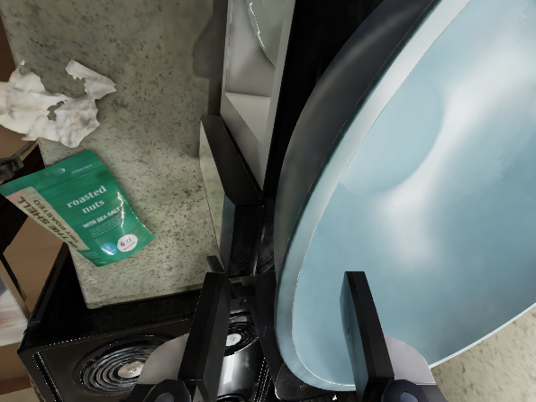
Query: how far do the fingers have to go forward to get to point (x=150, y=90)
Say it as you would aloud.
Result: thirty-four centimetres
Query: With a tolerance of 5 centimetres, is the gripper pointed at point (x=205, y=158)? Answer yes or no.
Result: no
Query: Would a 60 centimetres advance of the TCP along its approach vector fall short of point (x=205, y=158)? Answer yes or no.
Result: no
